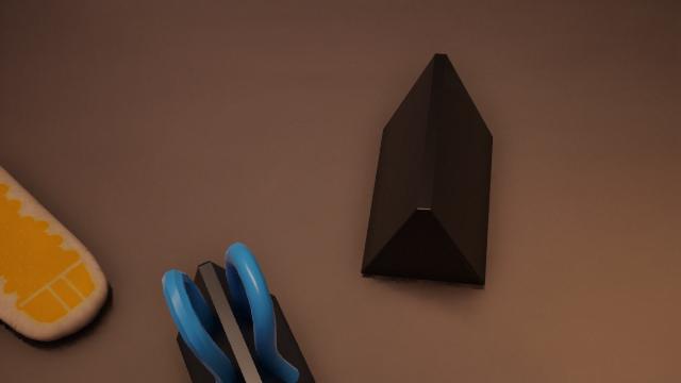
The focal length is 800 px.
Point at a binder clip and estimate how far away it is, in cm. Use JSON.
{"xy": [219, 322], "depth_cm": 17.4}
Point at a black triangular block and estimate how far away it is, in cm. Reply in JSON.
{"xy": [442, 202], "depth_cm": 18.8}
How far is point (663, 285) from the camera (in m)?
0.202
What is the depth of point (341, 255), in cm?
21.4
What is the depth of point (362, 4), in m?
0.271
